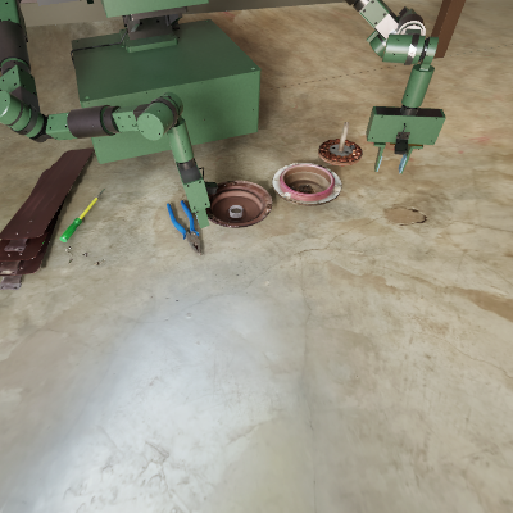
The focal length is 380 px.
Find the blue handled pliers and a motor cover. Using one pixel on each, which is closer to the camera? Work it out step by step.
Blue handled pliers: at (194, 241), depth ≈ 96.9 cm
Motor cover: at (299, 176), depth ≈ 113.5 cm
Comparison: 96.9 < 113.5
Answer: blue handled pliers
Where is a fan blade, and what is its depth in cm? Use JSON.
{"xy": [50, 196], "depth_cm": 111.4}
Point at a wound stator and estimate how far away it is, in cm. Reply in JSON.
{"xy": [349, 155], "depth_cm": 114.7}
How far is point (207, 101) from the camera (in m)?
1.09
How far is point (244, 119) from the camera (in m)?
1.17
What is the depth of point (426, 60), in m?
0.78
